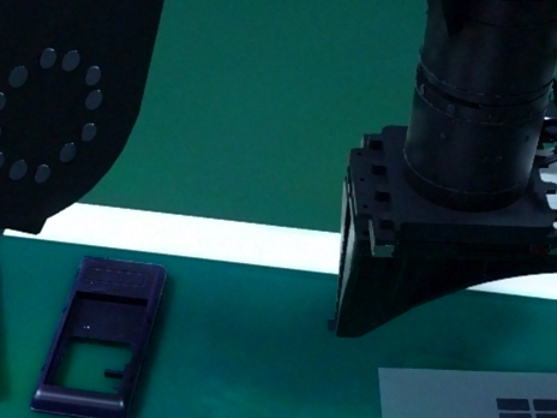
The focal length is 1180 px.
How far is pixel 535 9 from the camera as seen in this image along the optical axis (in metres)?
0.471

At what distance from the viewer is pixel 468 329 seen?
0.710 meters

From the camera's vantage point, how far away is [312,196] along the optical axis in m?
0.806

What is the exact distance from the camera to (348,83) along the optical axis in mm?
916

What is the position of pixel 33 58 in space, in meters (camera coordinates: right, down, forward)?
(-0.057, -0.035, 0.275)

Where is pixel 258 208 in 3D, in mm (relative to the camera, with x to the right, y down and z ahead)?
(-13, 0, 793)

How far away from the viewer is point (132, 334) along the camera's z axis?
0.684 m

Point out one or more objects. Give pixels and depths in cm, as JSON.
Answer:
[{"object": "white strip", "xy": [283, 243], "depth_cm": 76.2}]

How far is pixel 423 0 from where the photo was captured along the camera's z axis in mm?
1020

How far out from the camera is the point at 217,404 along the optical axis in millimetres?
653

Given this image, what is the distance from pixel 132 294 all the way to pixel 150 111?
0.214 m

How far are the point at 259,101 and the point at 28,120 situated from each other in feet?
2.011

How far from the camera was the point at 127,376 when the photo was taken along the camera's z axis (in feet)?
2.130
